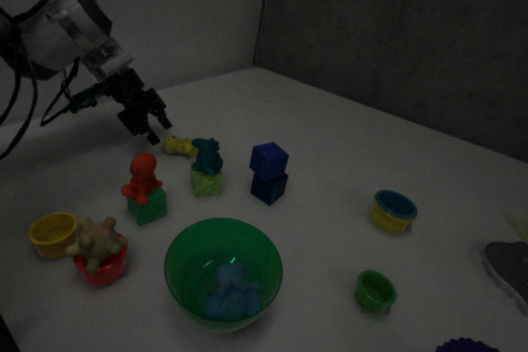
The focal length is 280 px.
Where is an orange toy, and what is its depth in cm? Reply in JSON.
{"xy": [137, 189], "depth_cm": 46.6}
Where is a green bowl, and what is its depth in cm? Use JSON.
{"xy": [197, 245], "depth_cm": 42.6}
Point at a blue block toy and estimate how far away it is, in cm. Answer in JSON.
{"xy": [269, 157], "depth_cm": 54.6}
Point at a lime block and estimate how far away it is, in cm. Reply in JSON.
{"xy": [206, 183], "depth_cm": 56.5}
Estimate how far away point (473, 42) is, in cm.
91.0
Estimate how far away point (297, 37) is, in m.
1.275
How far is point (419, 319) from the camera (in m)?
0.424
